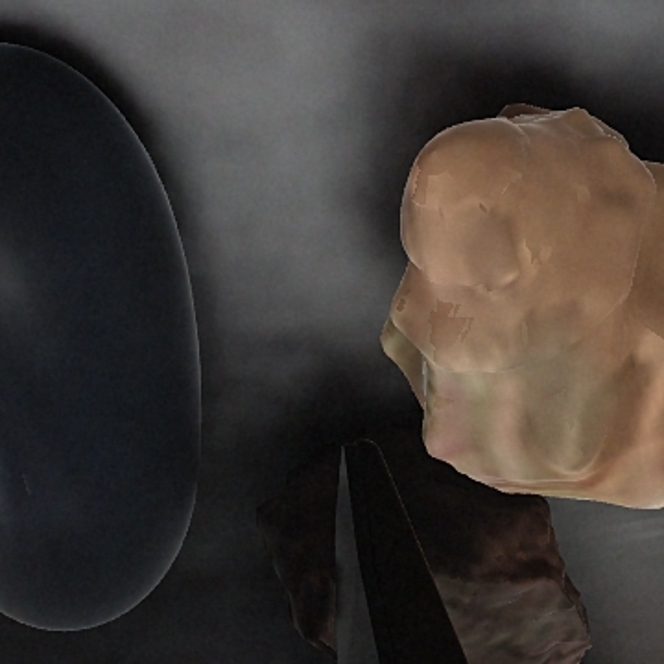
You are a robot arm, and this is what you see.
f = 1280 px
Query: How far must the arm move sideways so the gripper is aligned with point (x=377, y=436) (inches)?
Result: About 1.0 in to the right, I think.
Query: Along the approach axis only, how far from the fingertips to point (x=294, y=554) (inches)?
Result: Still 0.3 in.
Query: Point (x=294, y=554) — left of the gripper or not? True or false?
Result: False.
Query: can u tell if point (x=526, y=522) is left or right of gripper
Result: Right, no doubt.
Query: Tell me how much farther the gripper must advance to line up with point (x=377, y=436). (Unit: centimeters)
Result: Roughly 1.8 cm.
